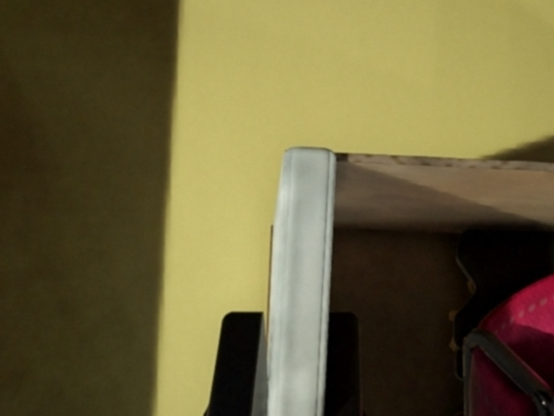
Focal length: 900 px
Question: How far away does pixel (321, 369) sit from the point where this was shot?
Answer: 4.8 inches

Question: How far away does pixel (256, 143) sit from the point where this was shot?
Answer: 8.2 inches

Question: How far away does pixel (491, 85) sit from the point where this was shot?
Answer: 8.4 inches

